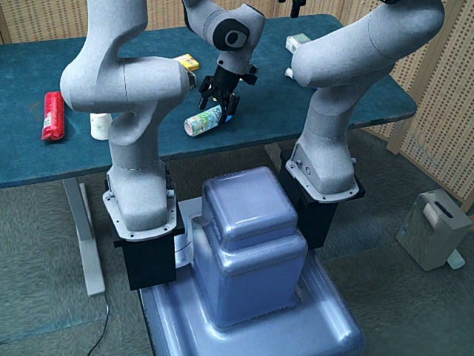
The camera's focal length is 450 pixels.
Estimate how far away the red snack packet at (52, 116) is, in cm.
132.6
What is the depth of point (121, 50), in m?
1.667
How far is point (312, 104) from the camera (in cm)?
113.9
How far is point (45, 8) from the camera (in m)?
1.956
